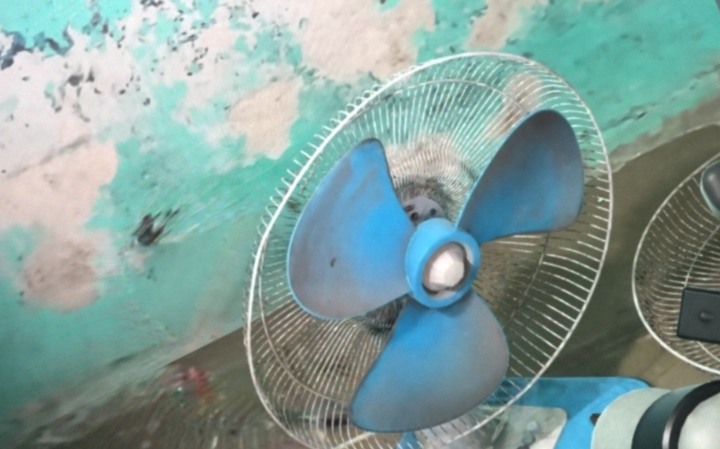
Between the spot at pixel 217,360 and the blue fan blade at 417,387, the one lying at greater depth is the spot at pixel 217,360.
The distance between the lens and the spot at pixel 436,328 is 3.30m.
The white back wire guard at 420,207 sits 3.28m from the camera.
distance from the spot at pixel 217,360 to the blue fan blade at 417,387 is roughly 0.57m
Seen from the camera, the spot at pixel 676,266 lies at a depth of 3.66m.
From the white back wire guard at 420,207 to the spot at pixel 676,266 it is 0.47m.
